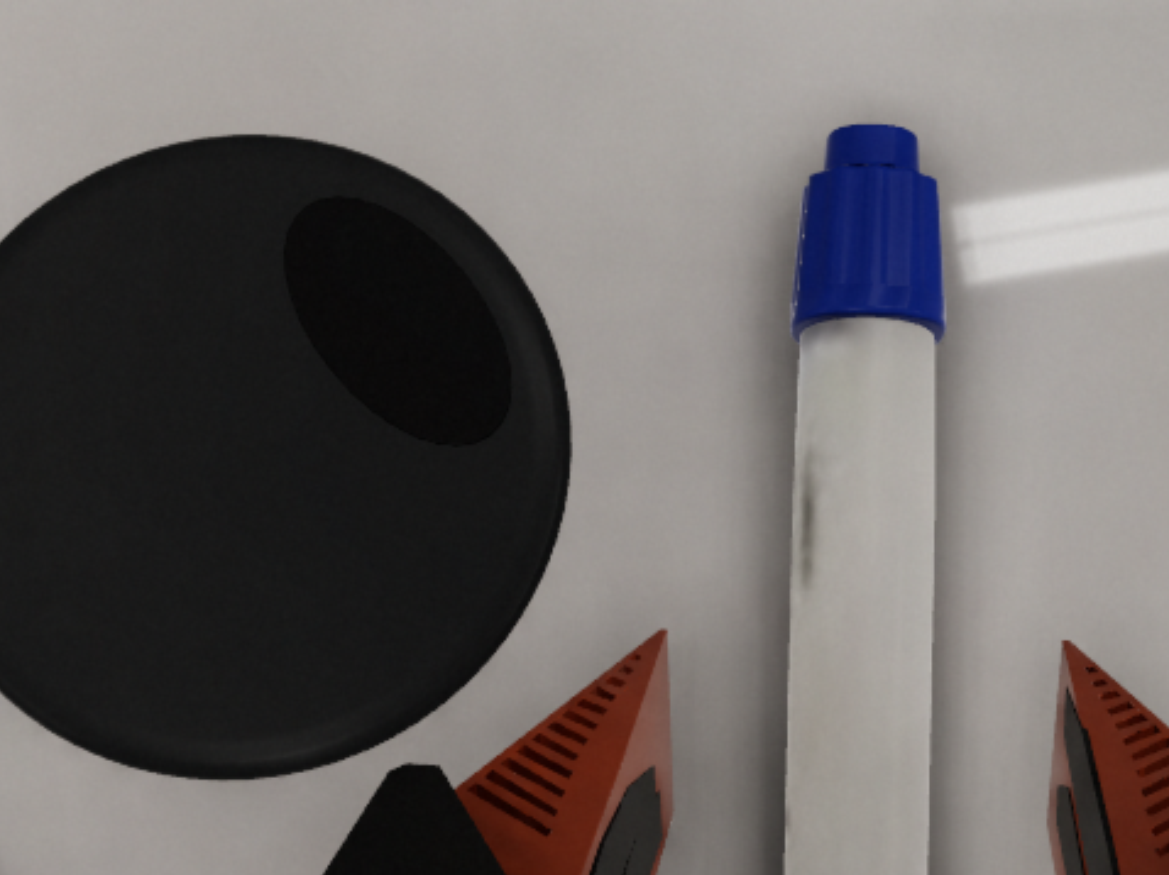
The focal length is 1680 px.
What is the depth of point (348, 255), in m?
0.232
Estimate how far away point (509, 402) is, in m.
0.230
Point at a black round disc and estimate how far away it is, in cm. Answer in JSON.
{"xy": [106, 507], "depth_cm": 22.6}
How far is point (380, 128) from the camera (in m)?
0.238
